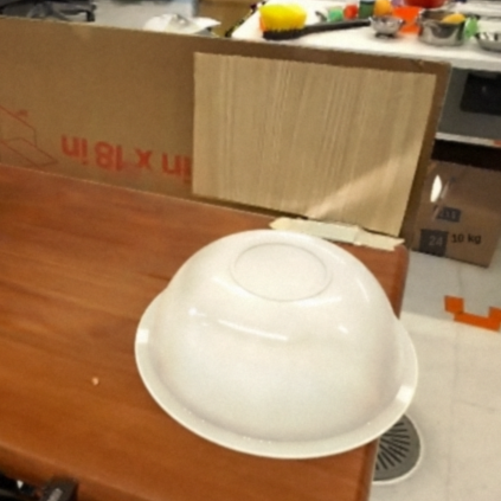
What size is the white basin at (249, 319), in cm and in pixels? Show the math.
Real span ≈ 17.4 cm
Opposite edges: (180, 268), (381, 434)
Span in pixels = √((381 - 180)² + (434 - 268)²) = 261 px
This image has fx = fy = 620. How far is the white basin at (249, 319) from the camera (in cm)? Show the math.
Distance = focal length · real span / span in pixels = 620 · 17.4 / 261 = 41.3 cm
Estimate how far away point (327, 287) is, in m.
0.41
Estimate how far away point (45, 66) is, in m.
0.66
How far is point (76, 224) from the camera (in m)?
0.62
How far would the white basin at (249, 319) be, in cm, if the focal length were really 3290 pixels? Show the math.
Distance = focal length · real span / span in pixels = 3290 · 17.4 / 261 = 219.3 cm
